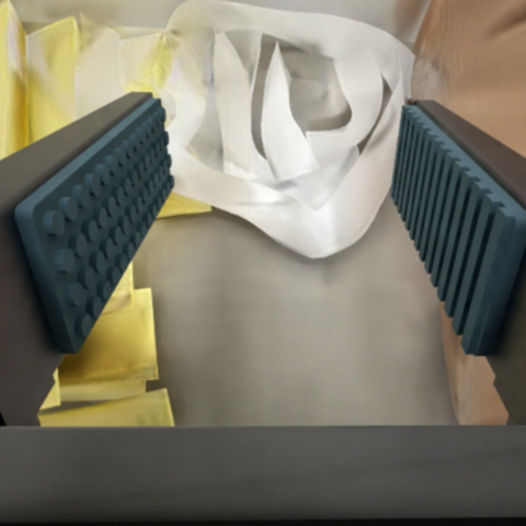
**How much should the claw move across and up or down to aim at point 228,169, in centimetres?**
Left by 2.7 centimetres, then down by 3.6 centimetres.

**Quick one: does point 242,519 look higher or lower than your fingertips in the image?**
Lower.

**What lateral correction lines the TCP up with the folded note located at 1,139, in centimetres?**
Left by 11.2 centimetres.

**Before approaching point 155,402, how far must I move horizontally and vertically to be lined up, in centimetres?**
Left by 5.2 centimetres, then down by 10.3 centimetres.

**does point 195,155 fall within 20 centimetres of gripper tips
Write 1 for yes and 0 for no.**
1

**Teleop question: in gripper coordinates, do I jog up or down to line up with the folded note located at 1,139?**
Down.

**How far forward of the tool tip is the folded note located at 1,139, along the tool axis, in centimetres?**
7.3 centimetres.

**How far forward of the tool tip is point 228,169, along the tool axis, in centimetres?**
8.6 centimetres.

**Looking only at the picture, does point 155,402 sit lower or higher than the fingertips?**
Lower.

